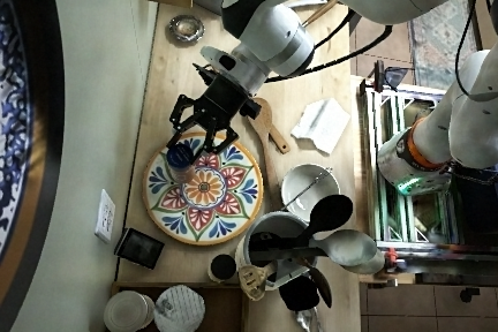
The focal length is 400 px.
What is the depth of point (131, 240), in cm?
78.4
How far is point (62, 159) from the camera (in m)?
0.418
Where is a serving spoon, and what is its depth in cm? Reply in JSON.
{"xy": [264, 255], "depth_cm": 81.5}
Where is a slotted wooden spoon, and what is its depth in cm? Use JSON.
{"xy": [247, 269], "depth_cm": 66.8}
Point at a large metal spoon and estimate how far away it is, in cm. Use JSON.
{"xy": [357, 253], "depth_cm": 71.8}
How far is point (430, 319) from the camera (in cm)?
192.5
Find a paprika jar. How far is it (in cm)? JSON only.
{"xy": [173, 157], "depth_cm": 77.4}
